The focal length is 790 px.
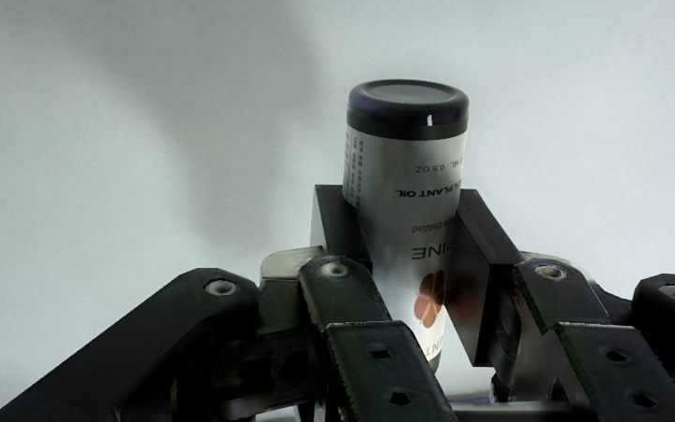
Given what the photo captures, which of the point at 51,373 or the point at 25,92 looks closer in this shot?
the point at 51,373

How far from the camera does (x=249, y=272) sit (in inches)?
8.63

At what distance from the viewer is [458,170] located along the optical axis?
6.14 inches

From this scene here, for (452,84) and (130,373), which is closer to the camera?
(130,373)

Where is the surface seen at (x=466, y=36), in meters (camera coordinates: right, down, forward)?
(0.032, -0.043, 0.200)

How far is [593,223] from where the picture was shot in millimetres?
225

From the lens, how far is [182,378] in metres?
0.13

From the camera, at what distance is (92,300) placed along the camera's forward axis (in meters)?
0.22

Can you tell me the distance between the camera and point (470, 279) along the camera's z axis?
150 millimetres

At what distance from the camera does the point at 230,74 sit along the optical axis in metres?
0.20

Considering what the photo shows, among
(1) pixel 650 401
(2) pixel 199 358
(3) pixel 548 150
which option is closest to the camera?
(1) pixel 650 401

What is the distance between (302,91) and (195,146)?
1.23 inches

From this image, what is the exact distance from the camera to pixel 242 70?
197 mm

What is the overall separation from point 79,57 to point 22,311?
7.5cm

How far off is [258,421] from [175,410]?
0.411 feet

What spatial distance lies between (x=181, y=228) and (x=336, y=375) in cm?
12.4

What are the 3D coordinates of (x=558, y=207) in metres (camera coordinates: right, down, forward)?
(0.061, -0.001, 0.222)

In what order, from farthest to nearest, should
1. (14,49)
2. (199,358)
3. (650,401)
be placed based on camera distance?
(14,49) > (199,358) > (650,401)

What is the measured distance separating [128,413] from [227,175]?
0.384 feet

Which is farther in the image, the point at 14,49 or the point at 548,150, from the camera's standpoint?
the point at 548,150

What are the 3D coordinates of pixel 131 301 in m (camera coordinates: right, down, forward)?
(-0.058, 0.025, 0.219)

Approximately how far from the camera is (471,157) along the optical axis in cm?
21.3

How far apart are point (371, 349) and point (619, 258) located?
152 mm
